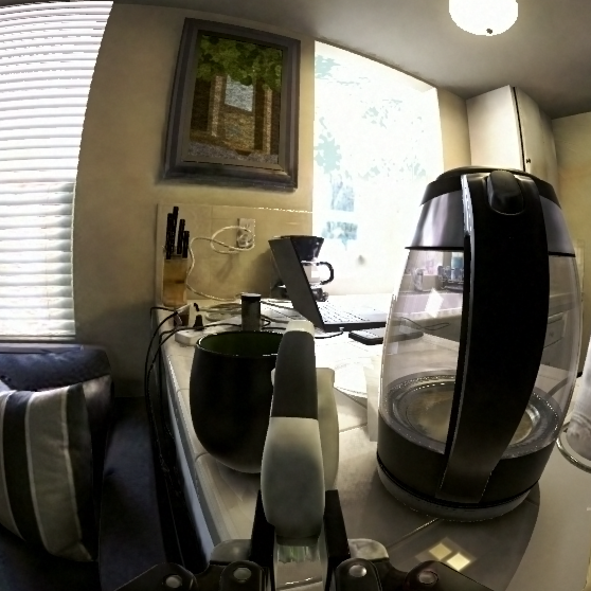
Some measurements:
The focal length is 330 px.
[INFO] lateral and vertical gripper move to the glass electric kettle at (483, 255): right 0.071 metres, then up 0.096 metres
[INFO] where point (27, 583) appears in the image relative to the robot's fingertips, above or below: below
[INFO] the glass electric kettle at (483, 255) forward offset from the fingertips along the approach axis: 0.011 metres
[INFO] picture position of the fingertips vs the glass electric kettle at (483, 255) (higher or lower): lower
